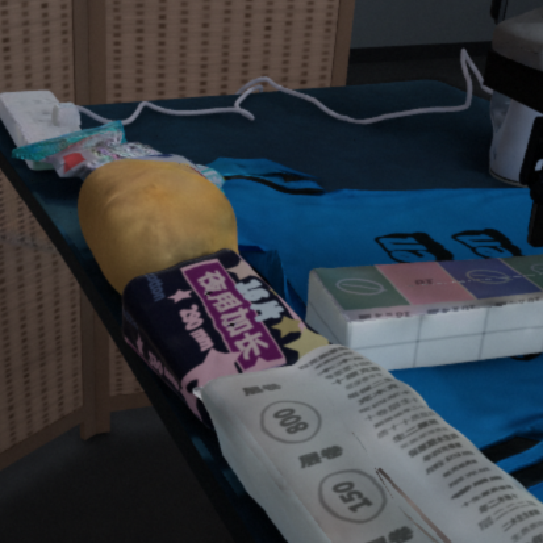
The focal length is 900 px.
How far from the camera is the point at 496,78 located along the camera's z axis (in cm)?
65.6

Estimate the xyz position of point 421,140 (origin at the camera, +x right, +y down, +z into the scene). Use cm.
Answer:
(18.9, -16.6, 115.4)

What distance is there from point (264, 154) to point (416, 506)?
69.3 cm

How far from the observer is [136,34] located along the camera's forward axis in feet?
4.96

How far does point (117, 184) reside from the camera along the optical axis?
2.289 ft

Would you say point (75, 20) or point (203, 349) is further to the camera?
point (75, 20)

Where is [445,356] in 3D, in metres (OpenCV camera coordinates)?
(0.126, 0.062, 0.666)

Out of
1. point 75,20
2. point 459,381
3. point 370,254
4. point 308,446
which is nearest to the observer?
point 308,446

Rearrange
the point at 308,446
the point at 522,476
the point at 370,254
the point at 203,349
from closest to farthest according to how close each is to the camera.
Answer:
the point at 308,446 < the point at 522,476 < the point at 203,349 < the point at 370,254

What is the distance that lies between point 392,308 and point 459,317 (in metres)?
0.05

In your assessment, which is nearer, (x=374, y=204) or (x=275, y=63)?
(x=374, y=204)

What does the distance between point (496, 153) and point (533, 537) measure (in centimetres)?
70.7

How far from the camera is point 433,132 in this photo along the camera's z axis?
1186 millimetres

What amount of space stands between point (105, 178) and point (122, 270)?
9.3cm

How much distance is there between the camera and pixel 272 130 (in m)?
1.15

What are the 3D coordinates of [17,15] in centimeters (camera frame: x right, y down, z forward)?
(-38.6, -39.0, 135.7)

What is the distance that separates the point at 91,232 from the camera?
70.1cm

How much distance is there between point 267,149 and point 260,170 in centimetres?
11.0

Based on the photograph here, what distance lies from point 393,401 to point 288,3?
1.23m

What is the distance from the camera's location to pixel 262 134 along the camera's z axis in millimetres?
1130

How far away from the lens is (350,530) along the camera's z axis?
16.18 inches

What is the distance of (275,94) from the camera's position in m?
1.30
